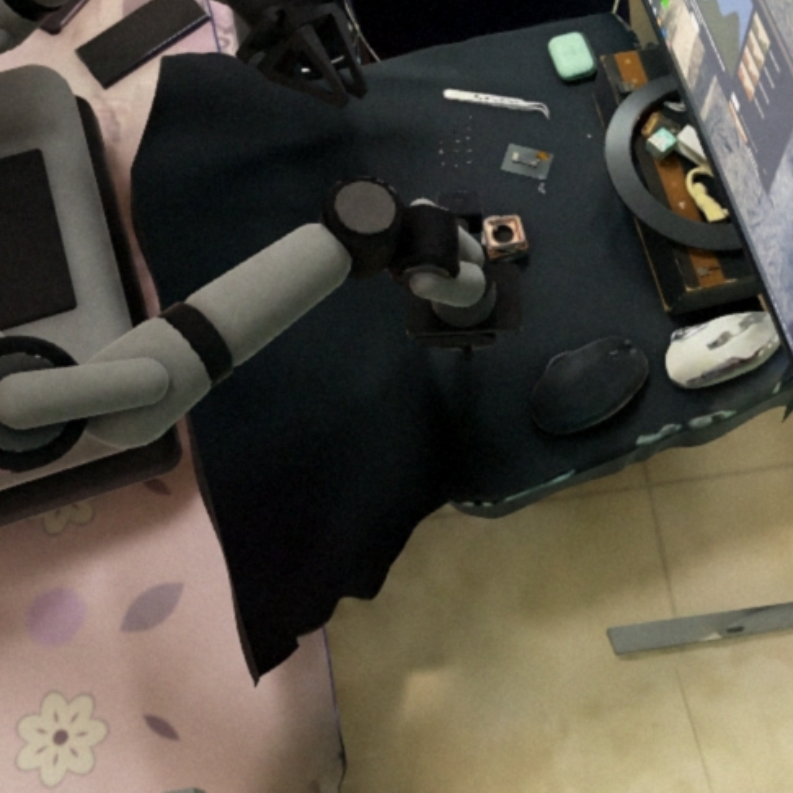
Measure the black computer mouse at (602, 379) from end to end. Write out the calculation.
Real span: about 12.4 cm
Endpoints: (530, 406), (647, 363)
Span in the image = sqrt((647 - 530)^2 + (406 - 363)^2) = 125 px
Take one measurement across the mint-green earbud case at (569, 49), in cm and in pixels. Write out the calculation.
Real span: about 5.6 cm
Endpoints: (563, 34), (581, 78)
Span in the image = sqrt((581 - 563)^2 + (78 - 34)^2) = 48 px
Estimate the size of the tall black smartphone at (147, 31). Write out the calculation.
Real span: about 16.4 cm
Endpoints: (89, 70), (195, 0)
Span in the image = sqrt((195 - 89)^2 + (70 - 0)^2) = 127 px
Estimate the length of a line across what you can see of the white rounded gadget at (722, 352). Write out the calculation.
Real span: about 6.0 cm
Endpoints: (713, 320), (729, 378)
Span in the image = sqrt((729 - 713)^2 + (378 - 320)^2) = 60 px
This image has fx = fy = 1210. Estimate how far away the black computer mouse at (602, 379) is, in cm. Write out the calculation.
Distance from the camera = focal length * real span / span in the image = 1210 * 12.4 / 125 = 120.0 cm
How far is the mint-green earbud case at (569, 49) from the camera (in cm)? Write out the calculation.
Distance from the camera = focal length * real span / span in the image = 1210 * 5.6 / 48 = 141.2 cm
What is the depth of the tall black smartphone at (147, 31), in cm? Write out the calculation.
Distance from the camera = focal length * real span / span in the image = 1210 * 16.4 / 127 = 156.3 cm
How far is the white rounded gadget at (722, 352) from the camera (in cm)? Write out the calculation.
Distance from the camera = focal length * real span / span in the image = 1210 * 6.0 / 60 = 121.0 cm
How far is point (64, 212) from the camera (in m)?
1.258
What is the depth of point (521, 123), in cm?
132.5
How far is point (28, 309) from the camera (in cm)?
120.0
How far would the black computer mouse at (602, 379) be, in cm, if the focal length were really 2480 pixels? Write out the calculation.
Distance from the camera = focal length * real span / span in the image = 2480 * 12.4 / 125 = 246.0 cm
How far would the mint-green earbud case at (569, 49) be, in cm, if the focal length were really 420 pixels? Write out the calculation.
Distance from the camera = focal length * real span / span in the image = 420 * 5.6 / 48 = 49.0 cm
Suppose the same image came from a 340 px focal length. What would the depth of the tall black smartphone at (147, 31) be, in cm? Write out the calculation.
Distance from the camera = focal length * real span / span in the image = 340 * 16.4 / 127 = 43.9 cm
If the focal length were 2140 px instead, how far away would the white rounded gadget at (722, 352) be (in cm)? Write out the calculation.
Distance from the camera = focal length * real span / span in the image = 2140 * 6.0 / 60 = 214.0 cm
